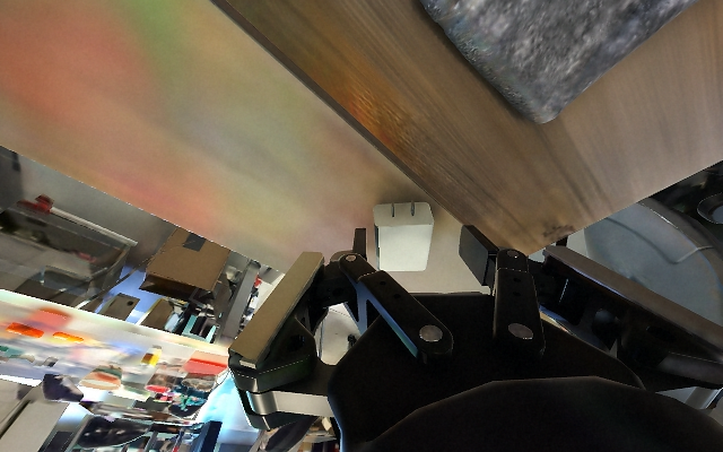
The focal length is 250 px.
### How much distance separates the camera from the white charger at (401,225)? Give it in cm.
15.7 cm.

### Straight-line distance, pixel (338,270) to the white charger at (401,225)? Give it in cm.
5.5 cm.

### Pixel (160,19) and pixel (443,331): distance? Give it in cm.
16.4 cm.

